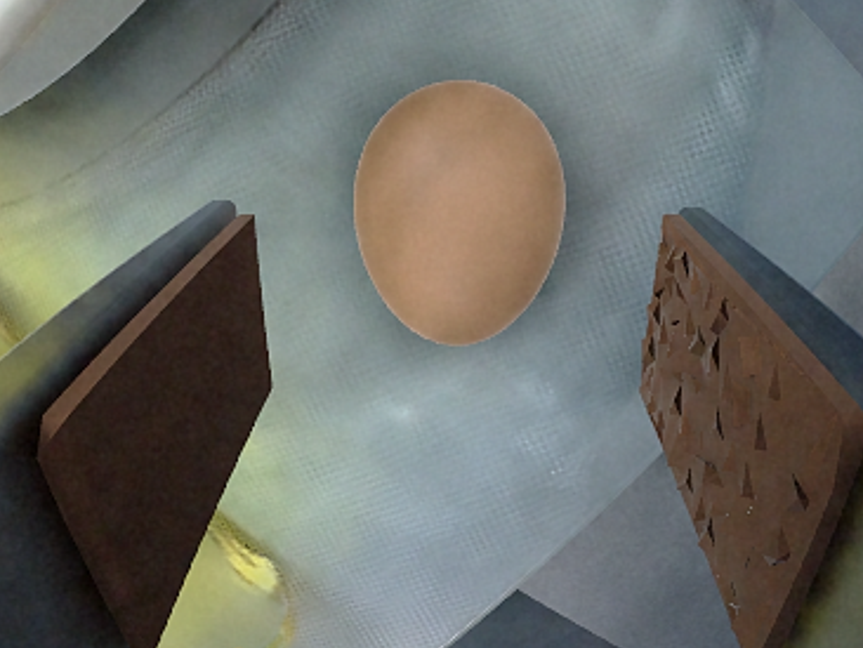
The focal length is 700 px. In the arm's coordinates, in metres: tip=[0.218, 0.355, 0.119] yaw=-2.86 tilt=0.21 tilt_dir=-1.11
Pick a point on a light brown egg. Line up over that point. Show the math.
Light brown egg: at (463, 182)
Spot straight below the gripper: (464, 266)
Error right in the image ≈ 0.000 m
Error up in the image ≈ 0.014 m
Image right, in the arm's axes = (cos(yaw), sin(yaw)) = (cos(-2.86), sin(-2.86)) = (-0.961, -0.278)
Image up, in the arm's axes = (-sin(yaw), cos(yaw)) = (0.278, -0.961)
Move = error right × image right + error up × image up = 0.000 × (-0.961, -0.278) + 0.014 × (0.278, -0.961) = (0.004, -0.013) m
Goal = tip + move = (0.218, 0.355) + (0.004, -0.013) = (0.222, 0.342) m
Length of the move = √(0.004² + (-0.013)²) = 0.014 m
Lined up already (within 0.02 m)? 0.014 < 0.02, so yes
